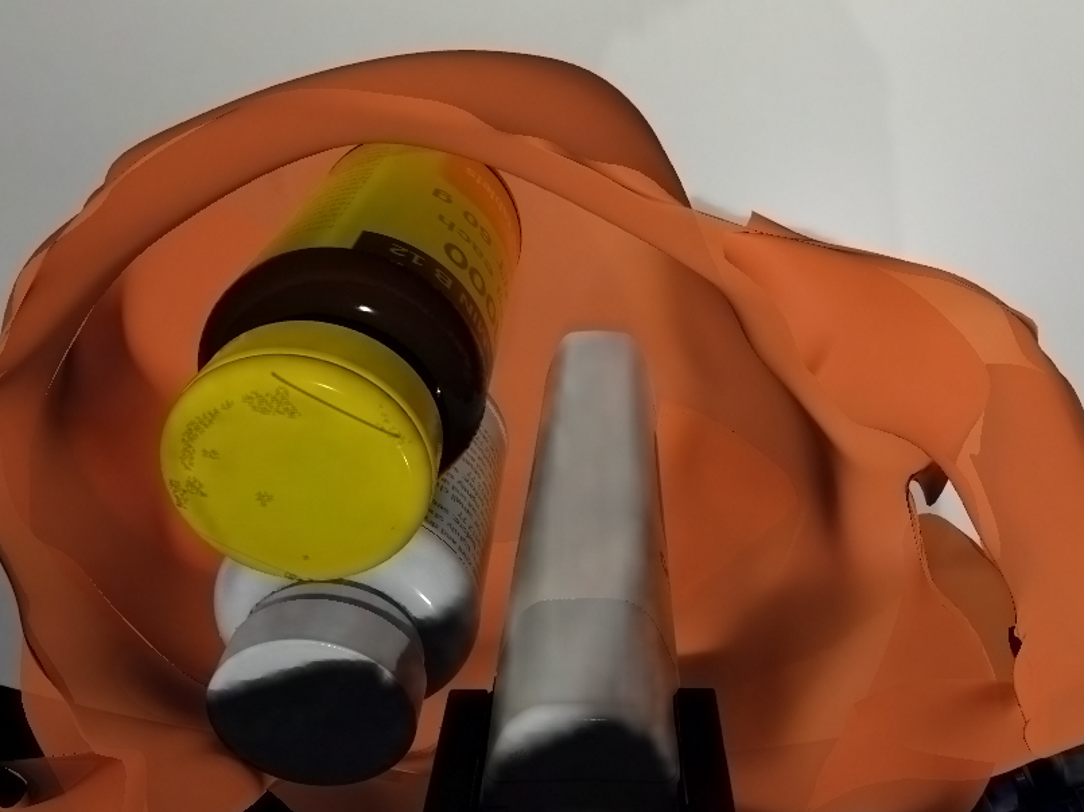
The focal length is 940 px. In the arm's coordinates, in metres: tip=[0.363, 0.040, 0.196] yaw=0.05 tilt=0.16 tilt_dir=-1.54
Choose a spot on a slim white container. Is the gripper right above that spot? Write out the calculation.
Slim white container: at (587, 498)
Going straight down, the gripper lands at: (594, 409)
Offset right in the image: about 0.000 m
Offset up in the image: about 0.025 m, after correcting for the viewing angle (in raw pixels, the point is below the landing spot)
Image right, in the arm's axes = (cos(yaw), sin(yaw)) = (cos(0.05), sin(0.05)) = (0.999, 0.050)
Image up, in the arm's axes = (-sin(yaw), cos(yaw)) = (-0.050, 0.999)
Move = offset right * image right + offset up * image up = 0.000 * (0.999, 0.050) + 0.025 * (-0.050, 0.999) = (-0.001, 0.025) m
Target = tip + move = (0.363, 0.040) + (-0.001, 0.025) = (0.362, 0.065) m
Distance to move = sqrt((-0.001)^2 + 0.025^2) = 0.025 m
Lined up (within 0.02 m)? 0.025 >= 0.02, so no
